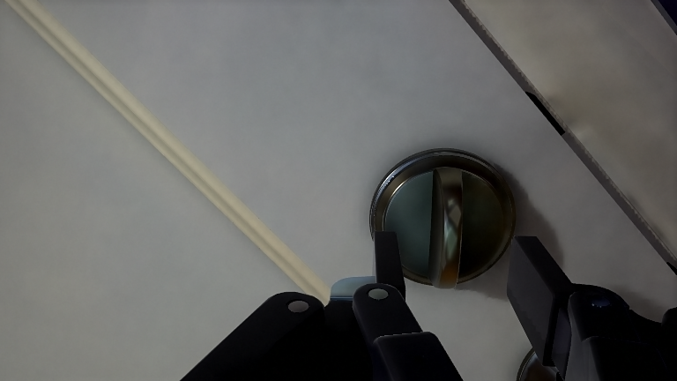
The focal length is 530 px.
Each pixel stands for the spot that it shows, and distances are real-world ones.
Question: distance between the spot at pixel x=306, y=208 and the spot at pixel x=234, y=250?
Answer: About 4.7 centimeters

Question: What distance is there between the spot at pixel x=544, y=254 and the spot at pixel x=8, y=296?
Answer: About 26.3 centimeters

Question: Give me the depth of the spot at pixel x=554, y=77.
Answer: About 21.0 centimeters

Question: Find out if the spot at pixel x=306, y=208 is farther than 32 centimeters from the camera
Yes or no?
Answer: No

